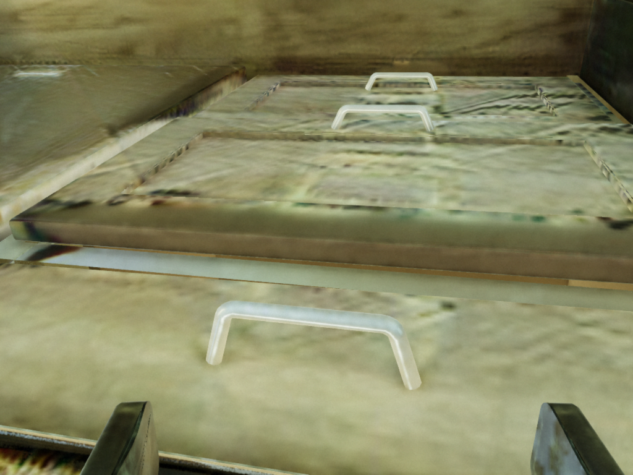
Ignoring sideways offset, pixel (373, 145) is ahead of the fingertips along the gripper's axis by 40 cm.
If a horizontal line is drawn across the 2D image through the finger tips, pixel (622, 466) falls below it.
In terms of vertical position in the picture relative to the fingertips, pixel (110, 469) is further down.
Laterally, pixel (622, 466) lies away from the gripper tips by 11 cm right.
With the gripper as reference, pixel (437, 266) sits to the right.
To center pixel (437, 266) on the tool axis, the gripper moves 7 cm right and 5 cm down.
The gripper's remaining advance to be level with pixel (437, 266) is 18 cm.
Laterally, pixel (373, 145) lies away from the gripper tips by 5 cm right.
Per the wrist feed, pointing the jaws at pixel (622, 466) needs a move down.
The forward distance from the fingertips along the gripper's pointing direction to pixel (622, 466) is 5 cm.
